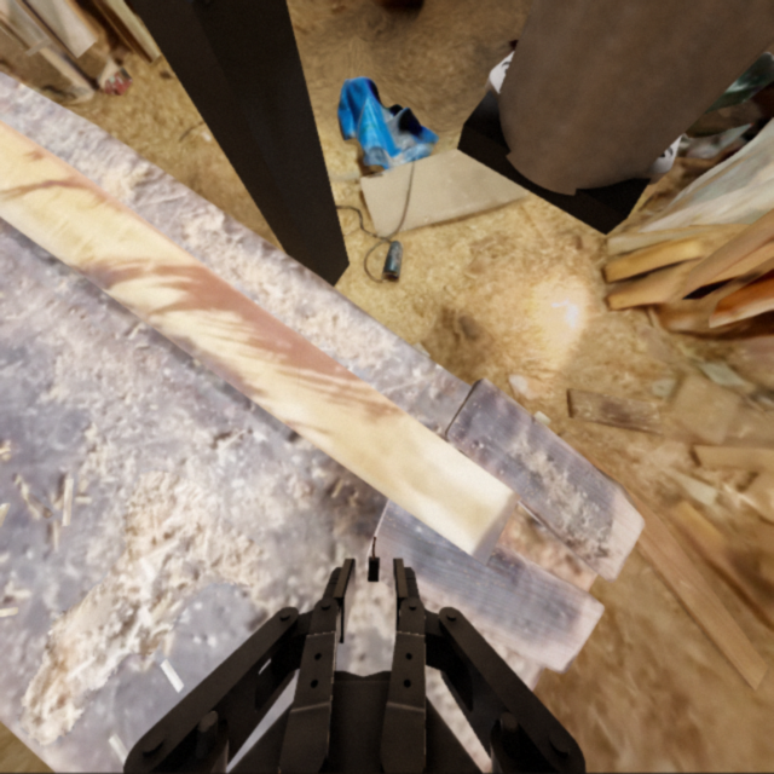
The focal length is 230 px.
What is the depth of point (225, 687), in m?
0.082
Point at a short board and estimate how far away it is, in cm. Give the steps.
Position in the image: (594, 413)
Edges: (612, 426), (618, 396)
Size in pixels = √((618 - 612)² + (426 - 396)²) = 31 px
True size ≈ 8.5 cm
Depth = focal length · true size / size in pixels = 230 · 8.5 / 31 = 63.1 cm
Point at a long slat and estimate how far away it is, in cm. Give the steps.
Position in the image: (726, 636)
Edges: (651, 565), (679, 545)
Size in pixels = √((679 - 651)² + (565 - 545)²) = 34 px
True size ≈ 7.1 cm
Depth = focal length · true size / size in pixels = 230 · 7.1 / 34 = 48.0 cm
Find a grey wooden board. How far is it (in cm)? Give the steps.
Position in the image: (519, 457)
Edges: (463, 402), (631, 551)
Size in pixels = √((631 - 463)² + (551 - 402)²) = 225 px
True size ≈ 17.0 cm
Depth = focal length · true size / size in pixels = 230 · 17.0 / 225 = 17.4 cm
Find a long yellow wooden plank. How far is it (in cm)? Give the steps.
Position in the image: (318, 399)
Edges: (218, 376), (266, 310)
Size in pixels = √((266 - 218)² + (376 - 310)²) = 82 px
True size ≈ 4.5 cm
Depth = focal length · true size / size in pixels = 230 · 4.5 / 82 = 12.6 cm
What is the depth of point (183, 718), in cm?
7.3
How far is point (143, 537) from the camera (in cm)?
18.3
